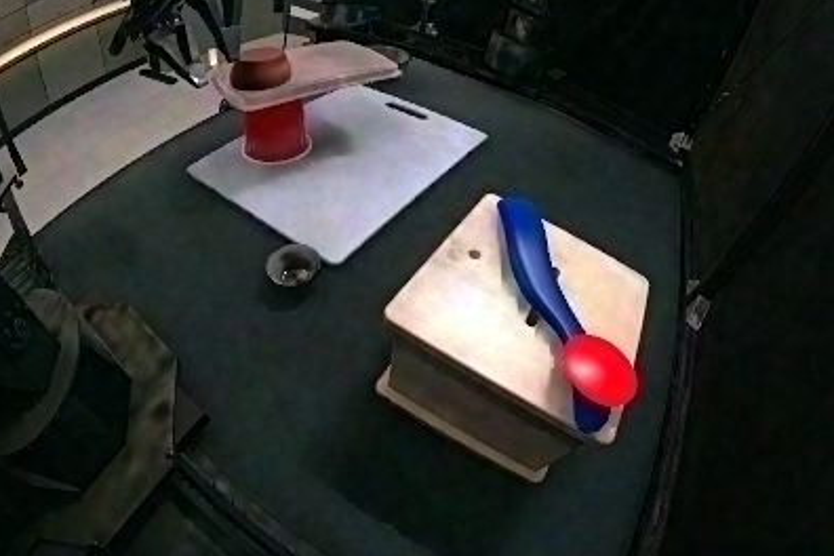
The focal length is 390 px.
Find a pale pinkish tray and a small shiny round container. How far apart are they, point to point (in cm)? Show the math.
Pale pinkish tray: pixel (281, 118), depth ≈ 40.9 cm
Small shiny round container: pixel (304, 262), depth ≈ 35.7 cm
Gap across the image ≈ 18.6 cm
Depth gap = 40.9 − 35.7 = 5.2 cm
Straight-line distance = √(gap across the image² + depth gap²) = √(18.6² + 5.2²) = 19.3 cm
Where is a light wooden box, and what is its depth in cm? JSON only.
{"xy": [468, 312], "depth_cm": 22.4}
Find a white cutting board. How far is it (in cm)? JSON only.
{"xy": [384, 165], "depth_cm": 47.5}
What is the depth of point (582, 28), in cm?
74.8
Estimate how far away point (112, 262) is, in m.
0.320
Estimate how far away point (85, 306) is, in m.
0.249
